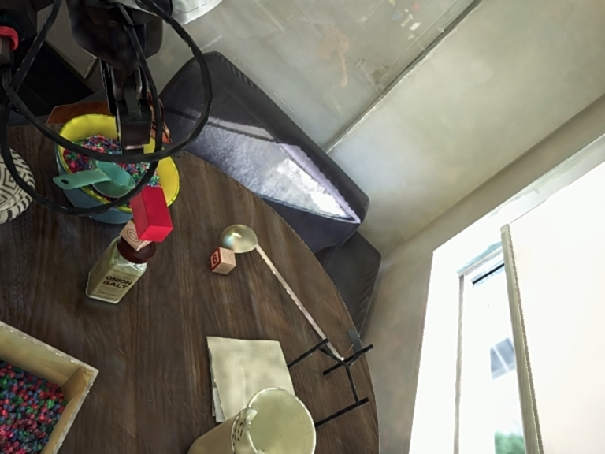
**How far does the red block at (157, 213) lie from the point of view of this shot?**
53.9 cm

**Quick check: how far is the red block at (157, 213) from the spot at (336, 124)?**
167.8 cm

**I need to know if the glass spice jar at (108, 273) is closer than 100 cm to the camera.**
Yes

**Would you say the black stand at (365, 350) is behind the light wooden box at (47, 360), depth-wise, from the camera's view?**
Yes

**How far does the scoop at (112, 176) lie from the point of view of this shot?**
70.7 cm

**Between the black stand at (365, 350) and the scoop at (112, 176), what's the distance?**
46.6 cm

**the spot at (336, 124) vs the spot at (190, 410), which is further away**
The spot at (336, 124)

